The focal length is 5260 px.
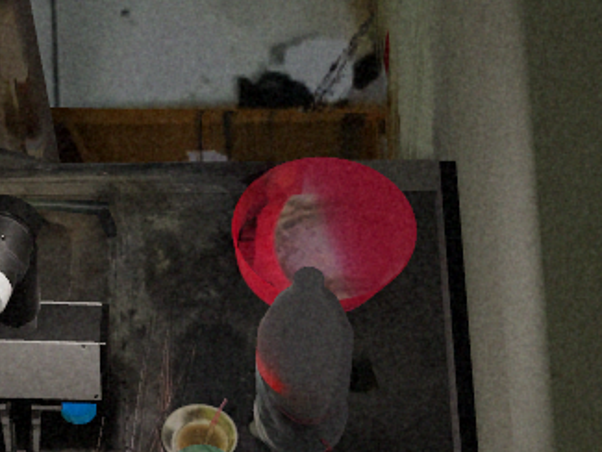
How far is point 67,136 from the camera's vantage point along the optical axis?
5.399m

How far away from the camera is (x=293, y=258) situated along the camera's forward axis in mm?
4672

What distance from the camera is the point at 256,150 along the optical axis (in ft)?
17.779

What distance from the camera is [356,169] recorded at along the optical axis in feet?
15.421

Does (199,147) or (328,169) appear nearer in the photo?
(328,169)

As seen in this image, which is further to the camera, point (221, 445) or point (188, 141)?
point (188, 141)

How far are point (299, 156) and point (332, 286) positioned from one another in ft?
2.568

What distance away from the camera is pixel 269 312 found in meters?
4.441

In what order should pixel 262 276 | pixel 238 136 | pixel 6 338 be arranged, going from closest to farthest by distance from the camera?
pixel 6 338, pixel 262 276, pixel 238 136

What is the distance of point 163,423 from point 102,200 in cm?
25.4

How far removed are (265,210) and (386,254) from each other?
4.62 inches

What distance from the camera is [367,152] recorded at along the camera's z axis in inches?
213.47

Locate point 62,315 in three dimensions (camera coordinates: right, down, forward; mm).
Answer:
(-199, 75, 4378)

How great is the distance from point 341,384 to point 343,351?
0.042 metres

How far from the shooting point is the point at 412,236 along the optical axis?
4654 mm

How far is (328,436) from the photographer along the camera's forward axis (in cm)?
452.1

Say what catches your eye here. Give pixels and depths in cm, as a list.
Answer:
- grey plastic bottle [301, 415]: 448.4 cm
- pinkish red bowl [293, 226]: 469.4 cm

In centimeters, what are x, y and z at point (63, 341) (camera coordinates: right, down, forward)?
(-19.7, 9.6, 436.1)
